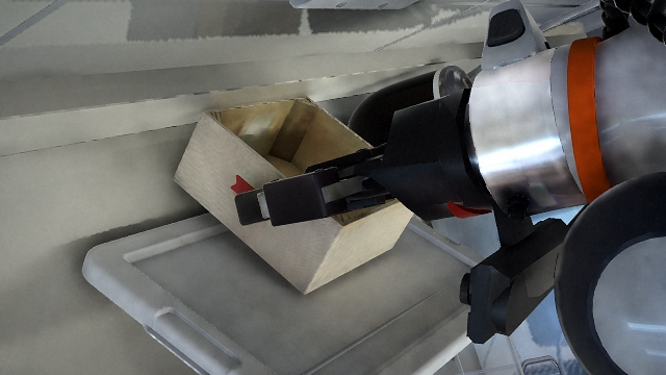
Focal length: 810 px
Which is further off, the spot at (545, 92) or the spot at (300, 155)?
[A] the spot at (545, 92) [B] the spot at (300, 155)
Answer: B
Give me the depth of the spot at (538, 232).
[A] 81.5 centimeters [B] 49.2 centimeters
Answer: B
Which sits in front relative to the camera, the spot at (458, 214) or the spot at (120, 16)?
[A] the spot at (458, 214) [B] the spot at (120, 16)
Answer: B
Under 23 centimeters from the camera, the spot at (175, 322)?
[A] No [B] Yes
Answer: A
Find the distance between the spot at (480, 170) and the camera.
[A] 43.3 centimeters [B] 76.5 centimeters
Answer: A
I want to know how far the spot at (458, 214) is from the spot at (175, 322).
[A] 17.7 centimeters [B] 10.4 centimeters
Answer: A
